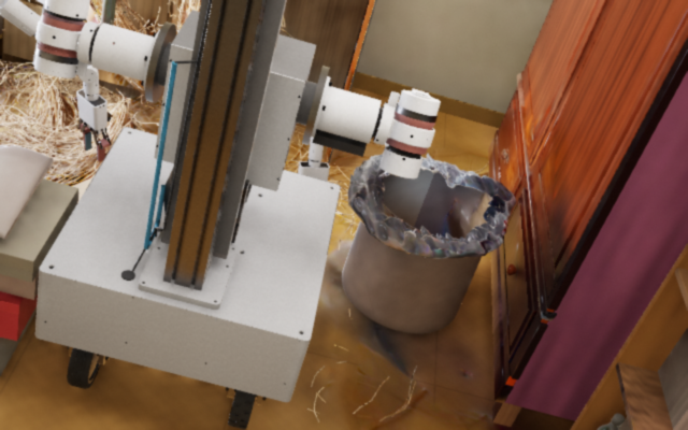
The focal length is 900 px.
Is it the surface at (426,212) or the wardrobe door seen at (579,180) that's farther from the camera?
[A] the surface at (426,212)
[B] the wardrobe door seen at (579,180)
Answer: [A]
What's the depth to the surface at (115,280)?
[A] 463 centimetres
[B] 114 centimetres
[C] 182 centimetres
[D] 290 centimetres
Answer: [C]
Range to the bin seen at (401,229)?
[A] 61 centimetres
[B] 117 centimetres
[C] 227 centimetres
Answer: [C]
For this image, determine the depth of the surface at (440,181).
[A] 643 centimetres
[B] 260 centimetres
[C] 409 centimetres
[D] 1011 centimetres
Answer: [B]
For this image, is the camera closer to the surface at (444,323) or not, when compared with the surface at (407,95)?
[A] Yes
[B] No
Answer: [B]
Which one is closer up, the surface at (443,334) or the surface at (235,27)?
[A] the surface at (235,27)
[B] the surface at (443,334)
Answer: [A]
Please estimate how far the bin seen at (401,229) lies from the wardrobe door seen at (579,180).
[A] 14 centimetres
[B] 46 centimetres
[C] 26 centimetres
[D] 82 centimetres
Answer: [B]
